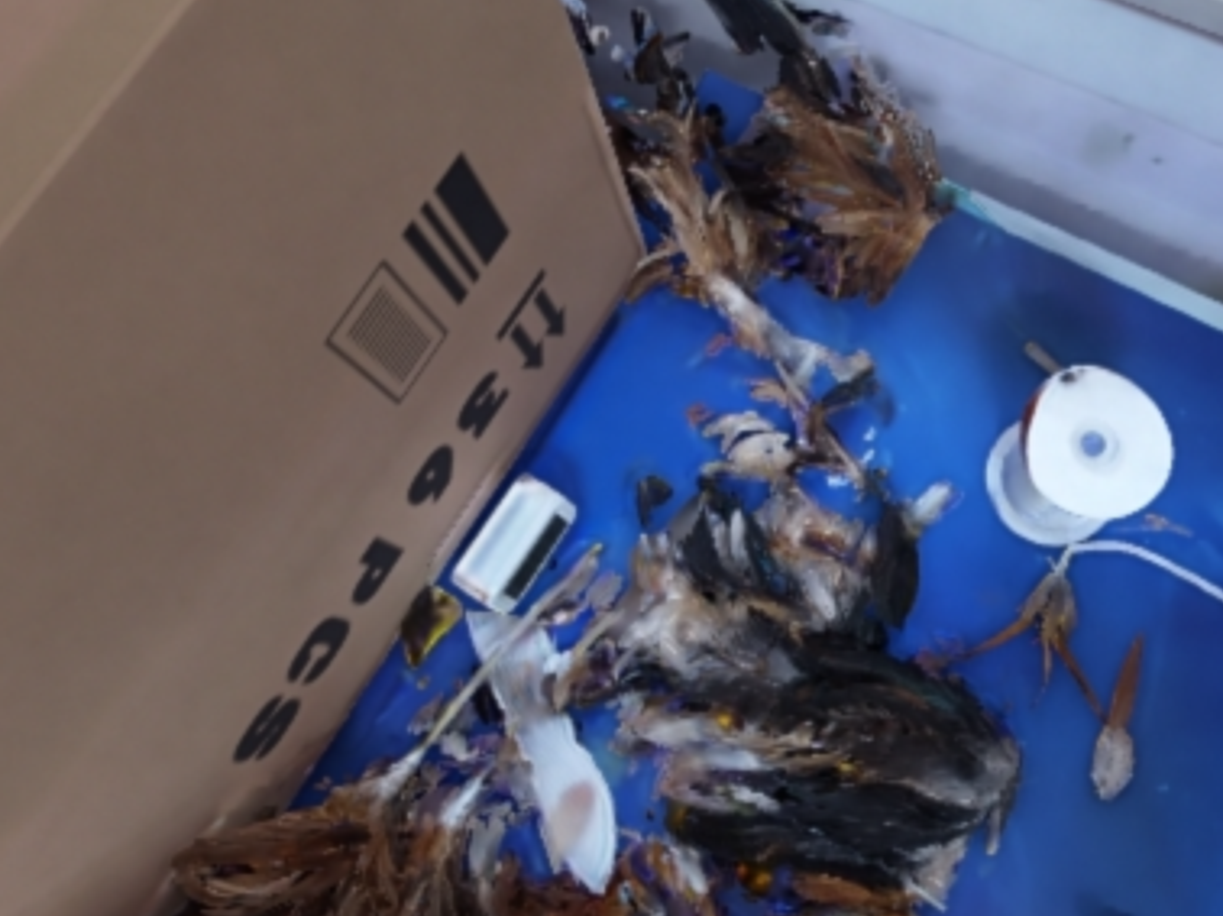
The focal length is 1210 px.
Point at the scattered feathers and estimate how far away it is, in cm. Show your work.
Location: (674, 603)
Edges: (639, 544), (749, 685)
Size in the image = √((749 − 639)² + (685 − 544)²) = 179 px
Real size ≈ 12.4 cm
Depth = focal length × real size ÷ size in the image = 1210 × 12.4 ÷ 179 = 83.8 cm
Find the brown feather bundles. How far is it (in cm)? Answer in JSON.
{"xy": [833, 173], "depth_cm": 89.6}
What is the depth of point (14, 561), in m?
0.445
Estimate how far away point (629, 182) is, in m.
0.866
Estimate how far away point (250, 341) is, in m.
0.513
